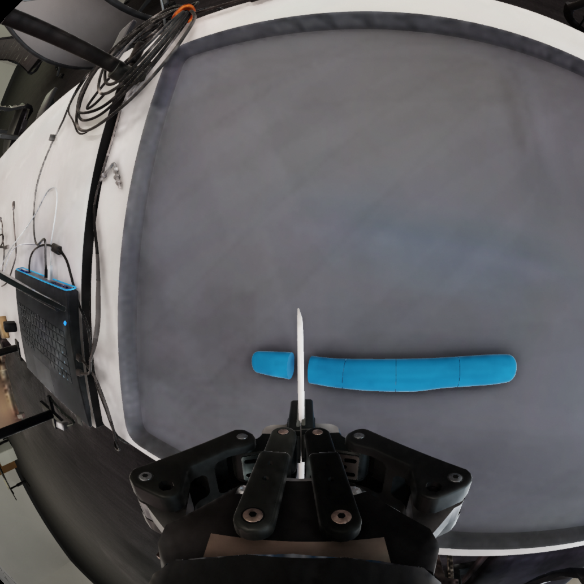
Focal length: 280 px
Is the gap between the camera and the blue cylinder seen at (487, 370) smaller than 95 mm? (Y/N)
Answer: N.
The spot at pixel (288, 438) is it farther from camera than the black laptop seen at (56, 356)? (Y/N)
Answer: N.
Is the spot at pixel (243, 5) less than 140 mm out from the lens? (Y/N)
Answer: N.
